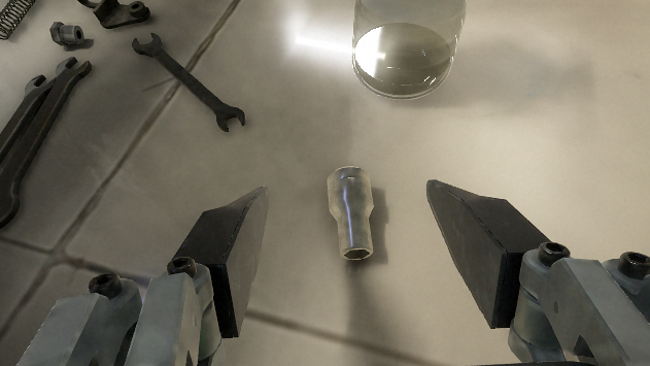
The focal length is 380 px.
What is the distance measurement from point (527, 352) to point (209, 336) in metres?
0.064

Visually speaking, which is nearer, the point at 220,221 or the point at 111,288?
the point at 111,288

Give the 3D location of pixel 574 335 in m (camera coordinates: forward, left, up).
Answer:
(0.056, -0.037, -0.023)

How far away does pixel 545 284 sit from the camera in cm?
6.8

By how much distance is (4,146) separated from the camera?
218mm

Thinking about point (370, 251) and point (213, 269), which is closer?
point (213, 269)

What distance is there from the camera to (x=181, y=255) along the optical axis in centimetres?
8.3

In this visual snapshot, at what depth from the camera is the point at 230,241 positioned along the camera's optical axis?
0.088 meters

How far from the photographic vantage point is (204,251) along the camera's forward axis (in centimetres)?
8.4

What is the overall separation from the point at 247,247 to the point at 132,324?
0.036 meters

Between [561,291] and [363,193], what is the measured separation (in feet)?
0.379

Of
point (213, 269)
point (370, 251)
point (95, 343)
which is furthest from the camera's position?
point (370, 251)

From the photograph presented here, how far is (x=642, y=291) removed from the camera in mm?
62

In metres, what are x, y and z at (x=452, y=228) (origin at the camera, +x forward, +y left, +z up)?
(0.111, -0.038, -0.013)

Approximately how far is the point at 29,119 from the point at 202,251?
22.2cm

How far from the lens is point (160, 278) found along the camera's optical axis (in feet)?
0.201

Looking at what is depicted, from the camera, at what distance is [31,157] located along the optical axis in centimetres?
21.5
